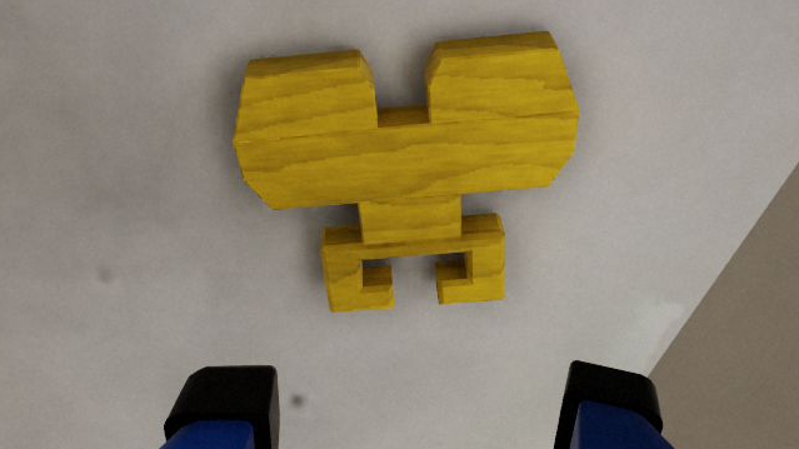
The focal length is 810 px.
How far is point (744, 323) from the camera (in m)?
0.155
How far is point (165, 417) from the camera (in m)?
0.165
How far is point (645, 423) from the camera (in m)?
0.098
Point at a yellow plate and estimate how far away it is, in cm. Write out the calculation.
Pixel: (315, 153)
Opposite edges: (255, 191), (567, 161)
Span in the image = sqrt((567 - 255)^2 + (191 - 161)^2) = 313 px
Physical span ≈ 4.8 cm
Distance from the camera = focal length * physical span / span in the image = 810 * 4.8 / 313 = 12.4 cm
